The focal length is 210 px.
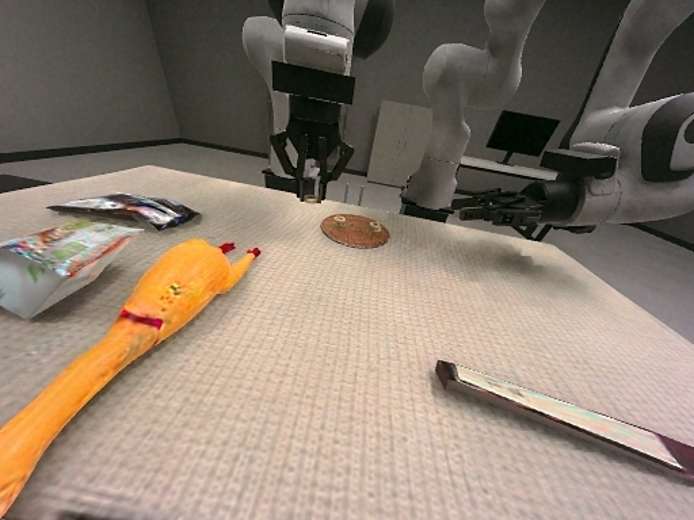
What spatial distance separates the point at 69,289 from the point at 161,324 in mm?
113

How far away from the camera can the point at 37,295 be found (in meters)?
0.194

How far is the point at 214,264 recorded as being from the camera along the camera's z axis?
234 mm

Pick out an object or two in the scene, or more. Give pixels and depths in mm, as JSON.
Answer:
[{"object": "round brown woven mat", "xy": [355, 237], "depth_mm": 435}, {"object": "dark brown snack bag", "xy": [114, 209], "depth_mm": 357}, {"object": "rubber chicken", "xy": [198, 276], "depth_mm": 216}]

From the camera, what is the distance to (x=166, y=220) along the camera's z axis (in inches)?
14.23

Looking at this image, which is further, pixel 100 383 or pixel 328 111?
pixel 328 111

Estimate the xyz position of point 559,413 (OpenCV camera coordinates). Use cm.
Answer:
(19.0, 13.8, 18.7)

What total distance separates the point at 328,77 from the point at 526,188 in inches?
15.08

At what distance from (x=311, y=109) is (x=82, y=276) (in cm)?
31.1

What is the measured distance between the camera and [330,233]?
1.415 feet

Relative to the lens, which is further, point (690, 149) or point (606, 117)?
point (606, 117)

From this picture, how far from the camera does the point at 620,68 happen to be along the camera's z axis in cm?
34.3

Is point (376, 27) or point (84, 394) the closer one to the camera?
point (84, 394)

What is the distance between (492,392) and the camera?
18.8 cm

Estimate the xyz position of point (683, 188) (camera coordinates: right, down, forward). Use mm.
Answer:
(489, -103, 304)

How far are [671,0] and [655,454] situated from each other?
0.551m

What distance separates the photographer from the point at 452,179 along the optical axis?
25.76 inches

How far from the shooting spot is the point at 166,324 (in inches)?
7.55
